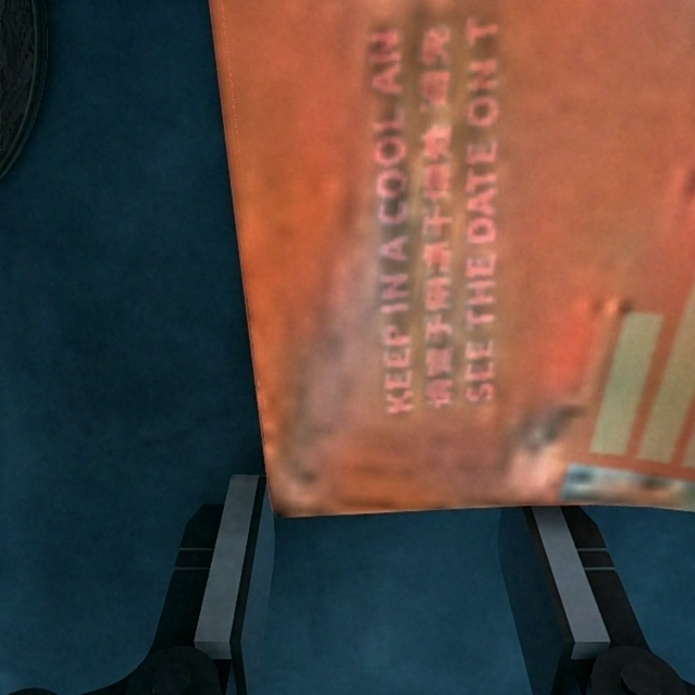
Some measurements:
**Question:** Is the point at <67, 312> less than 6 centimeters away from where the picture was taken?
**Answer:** No.

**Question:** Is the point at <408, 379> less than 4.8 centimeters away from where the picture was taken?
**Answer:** No.

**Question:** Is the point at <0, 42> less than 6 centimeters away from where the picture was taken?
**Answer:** No.

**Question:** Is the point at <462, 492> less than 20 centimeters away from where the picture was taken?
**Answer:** Yes.

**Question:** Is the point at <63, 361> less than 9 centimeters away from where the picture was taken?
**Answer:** No.

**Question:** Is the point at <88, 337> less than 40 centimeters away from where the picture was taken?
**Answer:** Yes.

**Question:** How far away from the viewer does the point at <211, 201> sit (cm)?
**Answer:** Maybe 13.9 centimeters.

